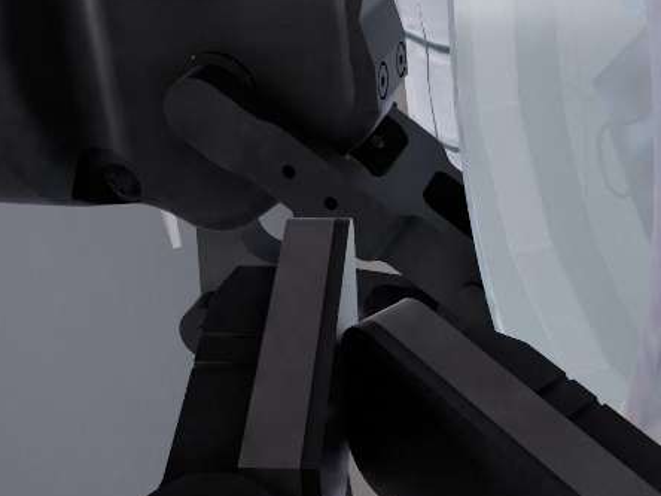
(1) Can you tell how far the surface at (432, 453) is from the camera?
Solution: 102 mm.
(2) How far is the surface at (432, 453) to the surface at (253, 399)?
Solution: 17 mm.
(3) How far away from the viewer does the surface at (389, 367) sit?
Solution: 103 mm.
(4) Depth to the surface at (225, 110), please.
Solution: 191 mm.
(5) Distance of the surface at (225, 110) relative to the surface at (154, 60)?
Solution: 19 mm.
